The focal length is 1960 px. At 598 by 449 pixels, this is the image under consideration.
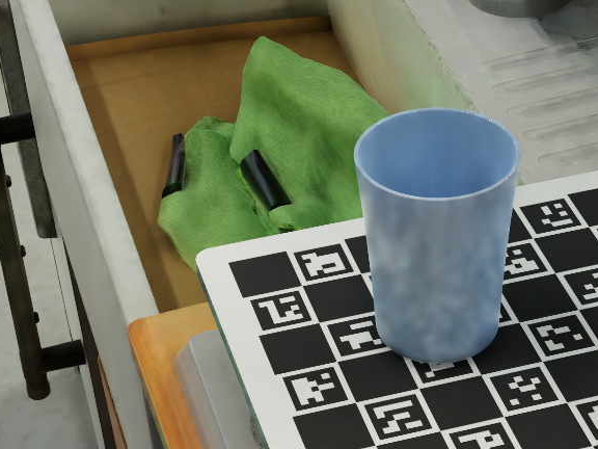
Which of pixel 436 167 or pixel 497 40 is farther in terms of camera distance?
pixel 497 40

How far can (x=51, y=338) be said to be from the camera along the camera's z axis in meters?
1.605

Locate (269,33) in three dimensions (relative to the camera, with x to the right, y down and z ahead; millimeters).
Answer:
(-16, -100, 1028)

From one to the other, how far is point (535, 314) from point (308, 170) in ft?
0.888

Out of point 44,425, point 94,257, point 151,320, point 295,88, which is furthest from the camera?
point 44,425

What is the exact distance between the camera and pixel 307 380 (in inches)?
23.59

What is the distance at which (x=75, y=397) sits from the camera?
1.544 m

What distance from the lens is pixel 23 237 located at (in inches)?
67.74

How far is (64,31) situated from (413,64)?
20.7 cm

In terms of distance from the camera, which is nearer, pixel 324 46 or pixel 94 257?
pixel 94 257

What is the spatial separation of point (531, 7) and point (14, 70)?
40.3cm

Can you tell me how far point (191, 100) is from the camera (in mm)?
973

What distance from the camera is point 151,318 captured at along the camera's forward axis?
704 millimetres

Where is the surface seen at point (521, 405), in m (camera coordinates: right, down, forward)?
(0.067, 0.054, 0.586)

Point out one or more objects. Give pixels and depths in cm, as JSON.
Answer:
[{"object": "light blue cup", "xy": [430, 310], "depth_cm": 58.7}]

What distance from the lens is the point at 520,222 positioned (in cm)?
66.0

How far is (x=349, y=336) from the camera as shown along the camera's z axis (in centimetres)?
61.5
